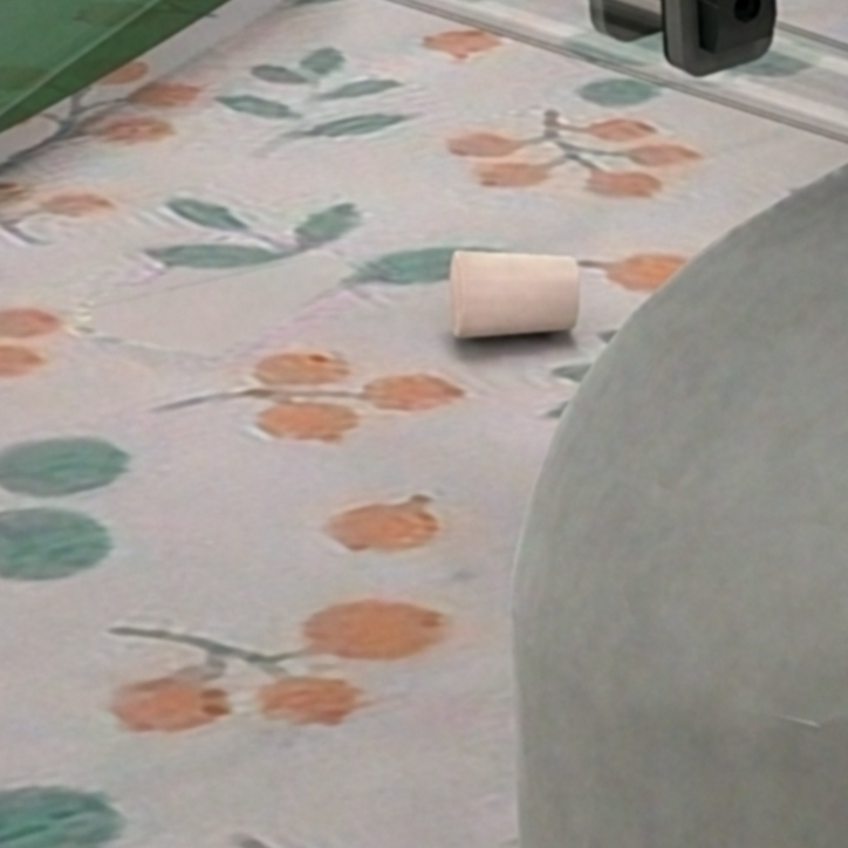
Compute the real length of the beige cork.
Answer: 3.0cm.
Does the width of the beige cork exceed 3cm? (Y/N)
Answer: N.
